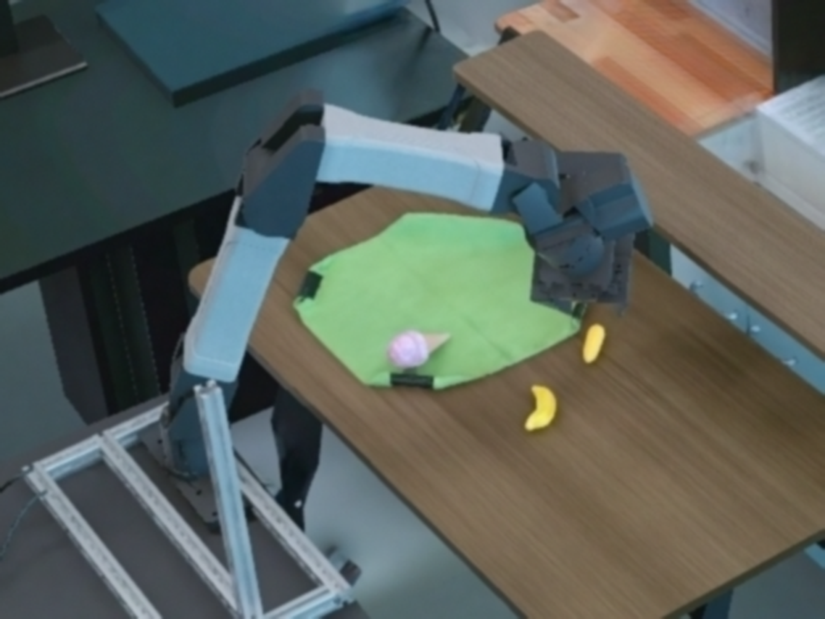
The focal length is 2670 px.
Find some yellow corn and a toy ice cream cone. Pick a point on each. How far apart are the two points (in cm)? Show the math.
Yellow corn: pixel (592, 340), depth ~ 288.9 cm
Toy ice cream cone: pixel (400, 352), depth ~ 287.4 cm
Gap in the image plane ~ 20.7 cm
Depth gap = 288.9 - 287.4 = 1.5 cm
Total distance = sqrt(gap in the image plane**2 + depth gap**2) = sqrt(20.7**2 + 1.5**2) = 20.8 cm
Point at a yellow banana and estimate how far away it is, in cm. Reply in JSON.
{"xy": [548, 398], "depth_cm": 281.6}
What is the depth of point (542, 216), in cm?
263.4
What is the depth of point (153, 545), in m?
2.783
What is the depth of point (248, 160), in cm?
264.9
